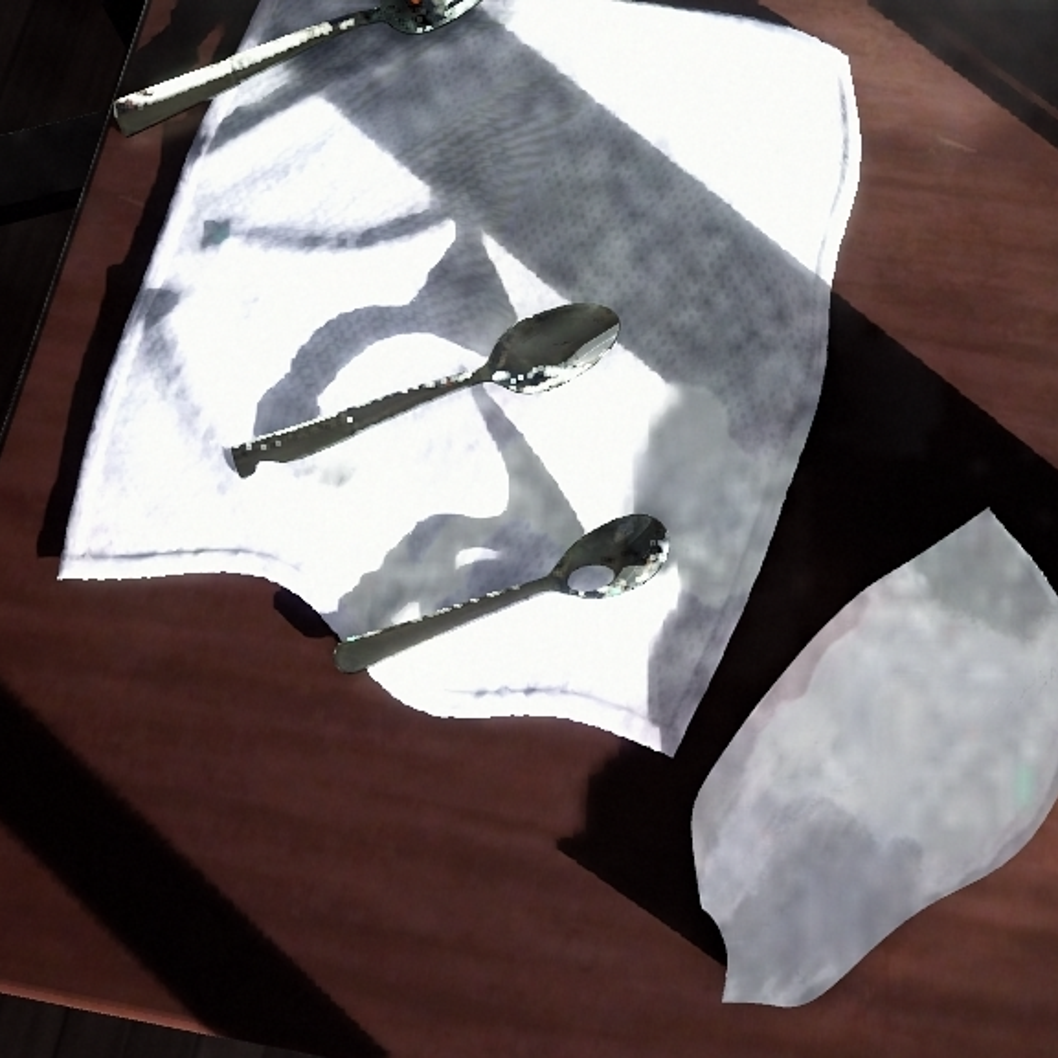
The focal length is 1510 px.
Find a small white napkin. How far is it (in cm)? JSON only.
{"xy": [864, 735], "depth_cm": 55.1}
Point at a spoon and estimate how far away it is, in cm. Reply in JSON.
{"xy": [581, 327], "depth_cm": 59.7}
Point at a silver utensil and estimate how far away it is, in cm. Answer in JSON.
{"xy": [166, 96], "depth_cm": 64.2}
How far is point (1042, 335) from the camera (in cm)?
60.5
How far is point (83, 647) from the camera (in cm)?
57.5
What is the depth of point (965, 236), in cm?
61.9
